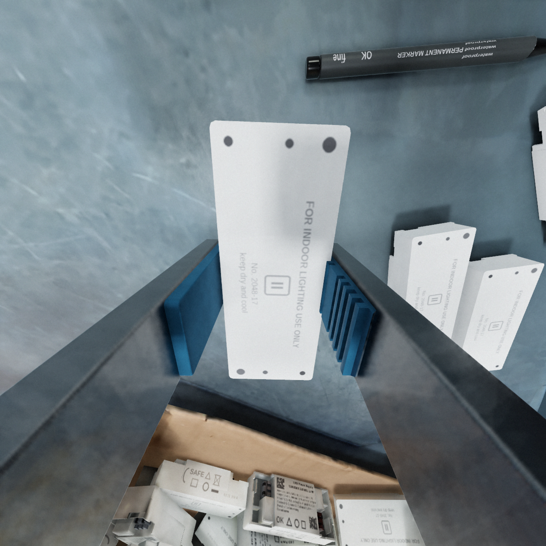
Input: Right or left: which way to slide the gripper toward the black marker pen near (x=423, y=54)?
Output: Right.
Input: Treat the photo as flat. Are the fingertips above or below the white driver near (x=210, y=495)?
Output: Above.
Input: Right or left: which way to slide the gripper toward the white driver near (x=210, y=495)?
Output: Left.
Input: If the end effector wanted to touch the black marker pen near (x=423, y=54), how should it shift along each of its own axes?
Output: 7.6 cm to the right, 9.2 cm up, 5.5 cm forward.
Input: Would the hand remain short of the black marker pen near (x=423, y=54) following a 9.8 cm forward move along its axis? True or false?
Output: False.
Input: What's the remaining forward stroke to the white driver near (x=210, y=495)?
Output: About 0.9 cm.
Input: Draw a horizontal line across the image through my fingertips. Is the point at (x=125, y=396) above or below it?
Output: Below.
